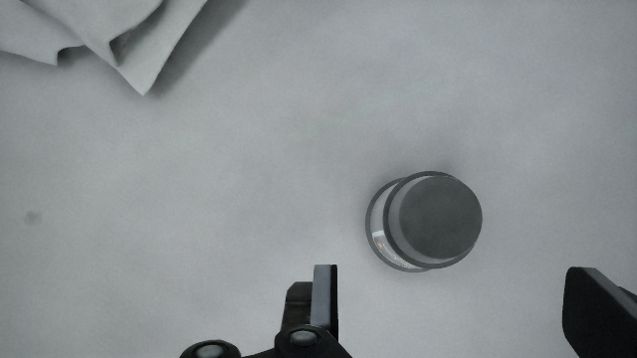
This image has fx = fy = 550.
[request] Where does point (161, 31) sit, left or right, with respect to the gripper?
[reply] For point (161, 31), it's left.
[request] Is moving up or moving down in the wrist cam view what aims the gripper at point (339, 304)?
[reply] Down.
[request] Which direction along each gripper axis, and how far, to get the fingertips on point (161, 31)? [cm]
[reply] Move 10.9 cm left, 7.6 cm up and 10.8 cm forward.
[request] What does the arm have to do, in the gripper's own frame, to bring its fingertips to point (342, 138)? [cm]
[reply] In the tool frame, the offset from the fingertips to point (342, 138) is 2.6 cm left, 2.6 cm up and 11.1 cm forward.
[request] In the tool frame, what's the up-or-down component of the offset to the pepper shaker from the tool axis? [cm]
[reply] Go 0.7 cm up.
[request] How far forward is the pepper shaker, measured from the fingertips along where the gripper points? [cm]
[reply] About 2.7 cm, forward only.
